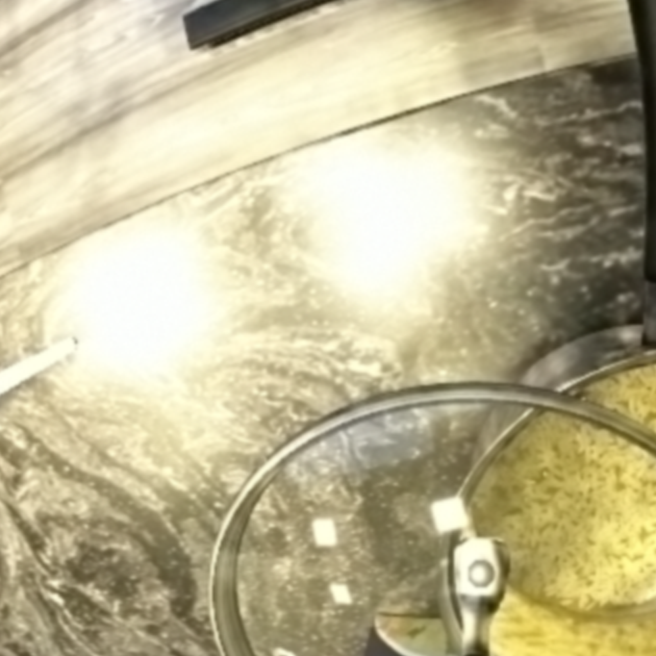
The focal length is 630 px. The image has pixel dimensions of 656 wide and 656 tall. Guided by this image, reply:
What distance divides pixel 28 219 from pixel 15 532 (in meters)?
1.159

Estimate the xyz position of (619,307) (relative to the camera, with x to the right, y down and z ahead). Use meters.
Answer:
(0.132, -0.010, 0.263)

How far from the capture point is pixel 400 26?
1.072 m

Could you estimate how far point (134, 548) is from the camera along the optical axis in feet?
1.198

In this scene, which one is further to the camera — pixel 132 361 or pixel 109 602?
pixel 109 602

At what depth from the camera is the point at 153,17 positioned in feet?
3.924

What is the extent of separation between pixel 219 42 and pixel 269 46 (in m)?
0.100

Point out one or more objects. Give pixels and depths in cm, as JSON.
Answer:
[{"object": "clear pot lid", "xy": [394, 627], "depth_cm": 15.0}]

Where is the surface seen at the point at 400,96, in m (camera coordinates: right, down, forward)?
(0.121, -0.426, 1.099)

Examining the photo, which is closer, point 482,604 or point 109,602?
point 482,604

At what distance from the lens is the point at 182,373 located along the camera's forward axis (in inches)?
12.92

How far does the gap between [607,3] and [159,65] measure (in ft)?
2.940

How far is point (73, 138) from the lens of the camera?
1296 mm

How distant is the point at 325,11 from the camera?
3.617 ft

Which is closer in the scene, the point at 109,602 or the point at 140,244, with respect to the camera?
the point at 140,244

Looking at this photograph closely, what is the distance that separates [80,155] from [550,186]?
4.169 ft

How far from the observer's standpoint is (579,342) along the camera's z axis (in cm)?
24.4

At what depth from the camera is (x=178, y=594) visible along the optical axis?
0.365 m
